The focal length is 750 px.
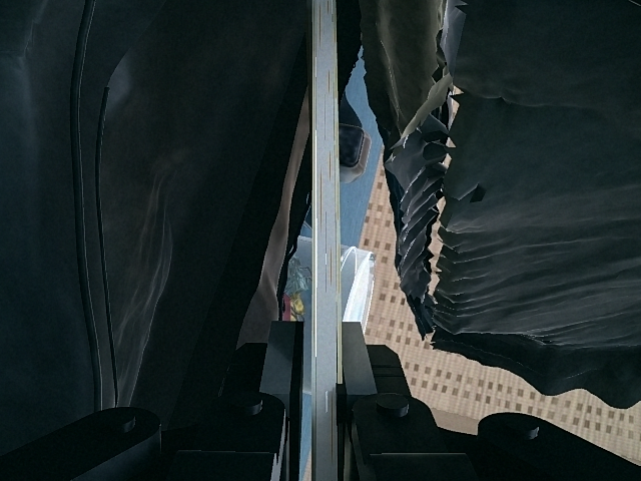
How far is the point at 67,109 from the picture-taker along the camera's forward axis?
14.9 cm

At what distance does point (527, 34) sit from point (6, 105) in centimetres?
9.3

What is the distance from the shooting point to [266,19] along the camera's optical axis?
37.0 cm

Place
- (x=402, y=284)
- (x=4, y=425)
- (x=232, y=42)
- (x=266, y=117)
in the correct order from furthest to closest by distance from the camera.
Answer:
1. (x=266, y=117)
2. (x=232, y=42)
3. (x=402, y=284)
4. (x=4, y=425)

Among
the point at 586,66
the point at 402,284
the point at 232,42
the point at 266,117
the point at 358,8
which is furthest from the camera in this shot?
the point at 358,8

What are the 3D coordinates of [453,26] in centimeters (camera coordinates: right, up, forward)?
(2.7, 4.3, 15.2)

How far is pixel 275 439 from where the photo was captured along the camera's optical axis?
4.12 inches

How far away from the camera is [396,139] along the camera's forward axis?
0.32m

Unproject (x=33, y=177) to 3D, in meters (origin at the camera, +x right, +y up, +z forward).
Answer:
(-0.054, 0.012, 0.141)

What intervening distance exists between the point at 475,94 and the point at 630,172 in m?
0.05

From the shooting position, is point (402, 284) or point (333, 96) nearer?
point (333, 96)

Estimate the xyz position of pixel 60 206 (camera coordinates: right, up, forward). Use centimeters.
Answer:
(-5.2, 0.7, 15.0)

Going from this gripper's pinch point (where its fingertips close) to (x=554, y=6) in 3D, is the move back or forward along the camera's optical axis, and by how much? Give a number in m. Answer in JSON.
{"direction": "back", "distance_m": 0.028}

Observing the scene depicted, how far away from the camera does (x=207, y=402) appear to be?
369 millimetres

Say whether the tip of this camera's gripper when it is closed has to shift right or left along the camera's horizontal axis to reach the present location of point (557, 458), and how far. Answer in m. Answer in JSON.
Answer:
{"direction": "right", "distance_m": 0.033}

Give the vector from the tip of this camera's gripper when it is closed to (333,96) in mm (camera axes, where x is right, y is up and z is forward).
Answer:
(4, 57, -3)

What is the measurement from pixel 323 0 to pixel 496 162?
0.172 ft

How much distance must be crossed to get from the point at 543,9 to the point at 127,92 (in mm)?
156

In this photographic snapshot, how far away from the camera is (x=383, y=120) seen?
32.4 cm

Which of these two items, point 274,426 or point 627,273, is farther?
point 627,273

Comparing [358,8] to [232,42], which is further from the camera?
[358,8]

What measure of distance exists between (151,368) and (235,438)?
23.5 centimetres

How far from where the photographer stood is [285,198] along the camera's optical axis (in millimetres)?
354

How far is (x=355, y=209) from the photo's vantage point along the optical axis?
0.81 meters

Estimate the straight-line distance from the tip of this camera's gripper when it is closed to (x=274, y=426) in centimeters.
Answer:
4.5

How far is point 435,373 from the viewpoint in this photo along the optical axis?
3.990ft
